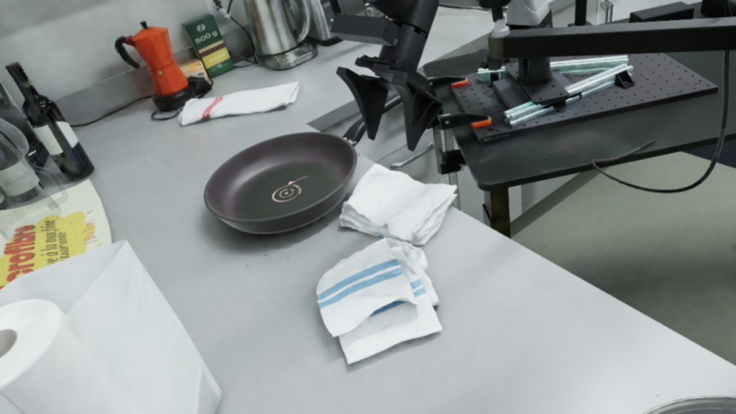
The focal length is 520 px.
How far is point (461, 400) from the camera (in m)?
0.625
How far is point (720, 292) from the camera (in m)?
1.765
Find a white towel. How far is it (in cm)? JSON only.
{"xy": [263, 100], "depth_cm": 146.9}
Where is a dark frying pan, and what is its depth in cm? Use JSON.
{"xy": [274, 191], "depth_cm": 107.5}
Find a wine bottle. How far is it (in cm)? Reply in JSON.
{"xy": [72, 169], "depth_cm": 129.3}
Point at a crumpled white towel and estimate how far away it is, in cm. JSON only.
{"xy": [392, 290], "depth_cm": 75.1}
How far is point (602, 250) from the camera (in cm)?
202.5
